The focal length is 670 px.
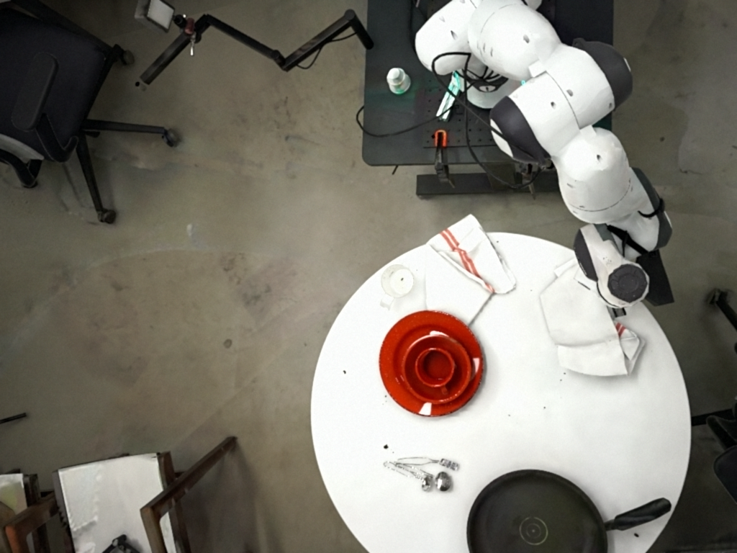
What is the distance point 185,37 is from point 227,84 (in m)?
1.115

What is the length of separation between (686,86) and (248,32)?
1649mm

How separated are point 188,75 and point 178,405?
1341mm

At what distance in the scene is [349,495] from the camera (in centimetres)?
170.9

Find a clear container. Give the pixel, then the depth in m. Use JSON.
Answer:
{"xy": [404, 271], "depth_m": 1.703}

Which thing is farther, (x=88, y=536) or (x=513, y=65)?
(x=88, y=536)

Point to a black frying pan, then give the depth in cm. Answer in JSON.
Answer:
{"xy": [567, 515], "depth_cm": 156.9}

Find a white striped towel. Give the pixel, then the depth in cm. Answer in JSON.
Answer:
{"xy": [465, 260], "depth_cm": 165.3}

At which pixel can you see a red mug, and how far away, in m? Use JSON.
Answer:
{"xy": [432, 369], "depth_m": 1.651}

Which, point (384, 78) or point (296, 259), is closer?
point (384, 78)

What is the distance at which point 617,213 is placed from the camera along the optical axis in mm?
1099

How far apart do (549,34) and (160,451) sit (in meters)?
2.262

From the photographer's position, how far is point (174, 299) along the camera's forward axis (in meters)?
2.683

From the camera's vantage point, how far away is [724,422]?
1.706 metres

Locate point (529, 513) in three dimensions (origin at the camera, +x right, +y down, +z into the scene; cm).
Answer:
(38.5, 56.5, 159.1)

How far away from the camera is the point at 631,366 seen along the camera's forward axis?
59.66 inches

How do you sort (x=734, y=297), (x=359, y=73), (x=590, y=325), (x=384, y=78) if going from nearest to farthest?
(x=590, y=325) < (x=384, y=78) < (x=734, y=297) < (x=359, y=73)

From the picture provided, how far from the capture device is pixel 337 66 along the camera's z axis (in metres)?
2.570

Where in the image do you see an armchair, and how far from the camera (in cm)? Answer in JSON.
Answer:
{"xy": [147, 518], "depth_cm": 197.3}

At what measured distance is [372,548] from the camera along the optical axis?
168.6 cm

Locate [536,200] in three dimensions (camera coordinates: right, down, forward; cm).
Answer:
(59.5, -26.9, 235.6)

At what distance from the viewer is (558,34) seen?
5.183 feet
